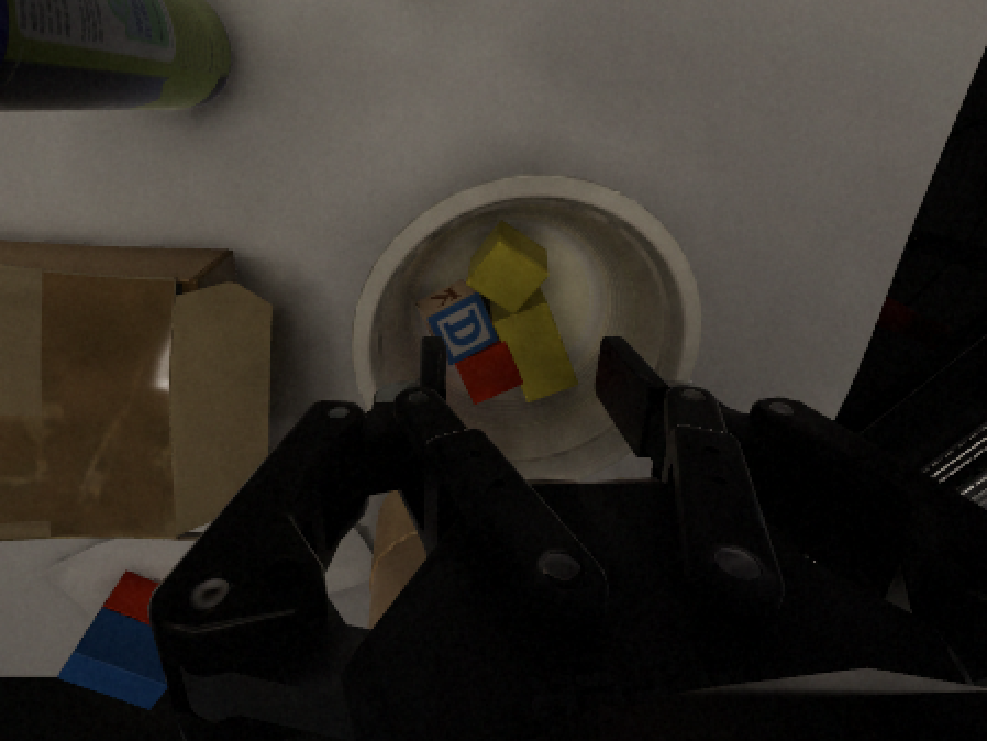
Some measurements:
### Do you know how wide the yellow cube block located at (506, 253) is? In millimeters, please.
Around 34mm

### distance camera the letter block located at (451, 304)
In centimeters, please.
Around 24.1cm

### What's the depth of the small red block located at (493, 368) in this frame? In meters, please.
Around 0.253m

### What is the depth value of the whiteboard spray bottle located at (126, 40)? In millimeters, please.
Around 149mm

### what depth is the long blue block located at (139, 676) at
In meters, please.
Around 0.301m

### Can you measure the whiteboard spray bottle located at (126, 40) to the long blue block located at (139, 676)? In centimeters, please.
Around 34.7cm

